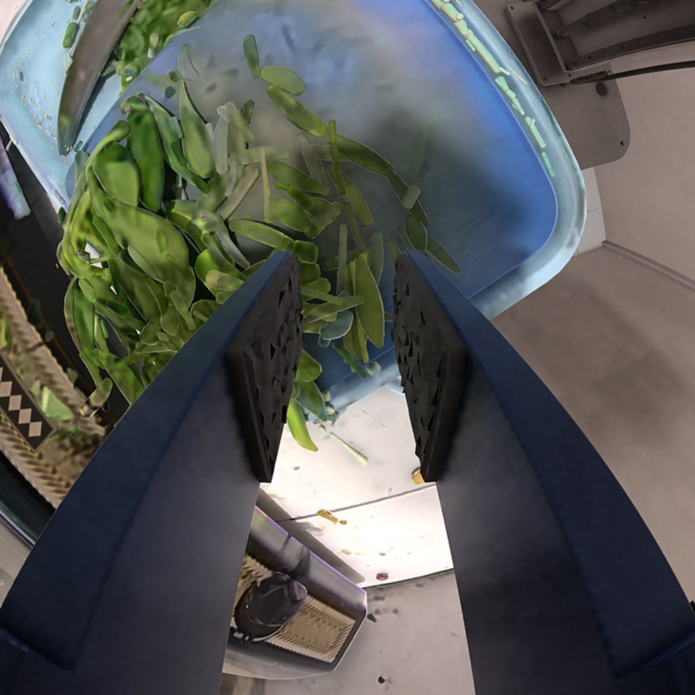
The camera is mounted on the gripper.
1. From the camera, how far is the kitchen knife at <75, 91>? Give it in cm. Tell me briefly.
It's about 9.5 cm away.
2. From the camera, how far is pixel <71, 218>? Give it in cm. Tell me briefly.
It's about 9.6 cm away.
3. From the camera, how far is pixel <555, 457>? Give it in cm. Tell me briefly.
It's about 2.3 cm away.
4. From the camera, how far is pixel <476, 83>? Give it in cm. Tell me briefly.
It's about 9.4 cm away.
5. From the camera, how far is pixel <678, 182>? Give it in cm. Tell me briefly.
It's about 45.9 cm away.
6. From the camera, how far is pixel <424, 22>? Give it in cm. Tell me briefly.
It's about 8.2 cm away.
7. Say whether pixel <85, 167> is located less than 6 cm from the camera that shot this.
No.
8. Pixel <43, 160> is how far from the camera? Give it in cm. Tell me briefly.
Close to 10.5 cm.
